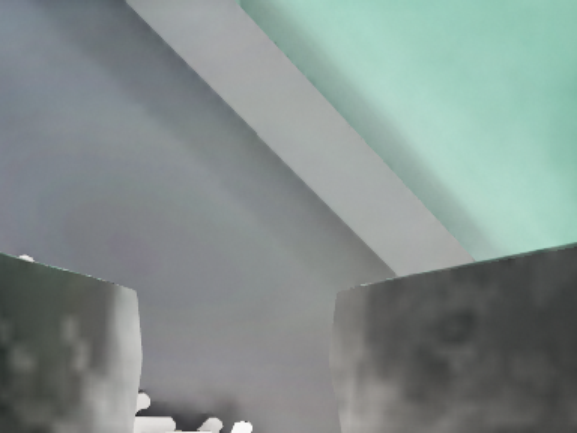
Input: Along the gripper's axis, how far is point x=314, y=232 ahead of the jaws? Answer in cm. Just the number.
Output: 4.5
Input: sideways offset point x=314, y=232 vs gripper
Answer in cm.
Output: right by 1.7
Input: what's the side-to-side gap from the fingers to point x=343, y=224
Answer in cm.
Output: right by 2.2
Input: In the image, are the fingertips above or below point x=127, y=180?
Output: below
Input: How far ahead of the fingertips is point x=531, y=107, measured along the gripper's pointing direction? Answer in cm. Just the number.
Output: 5.5
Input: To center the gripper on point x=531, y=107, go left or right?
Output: right
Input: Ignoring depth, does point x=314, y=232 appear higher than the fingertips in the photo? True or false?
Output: true
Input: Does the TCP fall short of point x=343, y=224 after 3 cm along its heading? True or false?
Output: true
